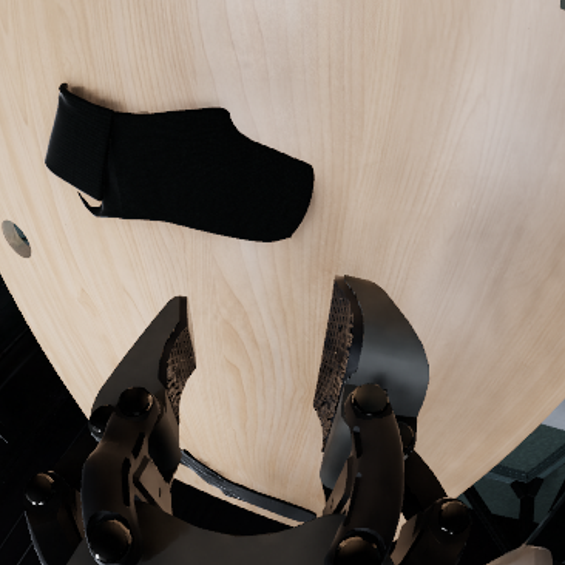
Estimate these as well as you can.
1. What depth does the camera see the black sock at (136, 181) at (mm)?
around 224 millimetres
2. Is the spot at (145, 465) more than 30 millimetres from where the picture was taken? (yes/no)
yes
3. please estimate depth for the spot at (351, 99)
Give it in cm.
around 16.1 centimetres
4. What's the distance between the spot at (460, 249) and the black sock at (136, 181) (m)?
around 0.194 metres
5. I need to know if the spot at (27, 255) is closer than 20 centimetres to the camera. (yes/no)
no
